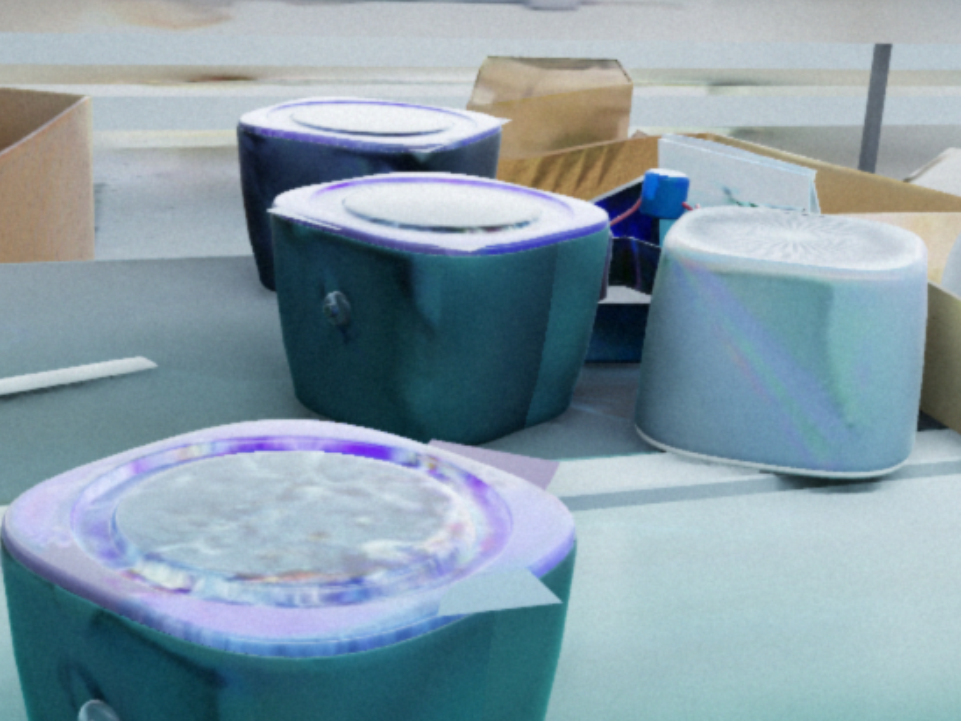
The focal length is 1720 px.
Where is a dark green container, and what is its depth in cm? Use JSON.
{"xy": [405, 346], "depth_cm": 79.3}
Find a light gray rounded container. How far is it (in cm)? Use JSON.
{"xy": [788, 378], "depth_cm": 80.2}
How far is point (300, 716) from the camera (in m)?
0.432
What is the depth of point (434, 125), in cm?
104.4
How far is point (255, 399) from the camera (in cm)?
87.4
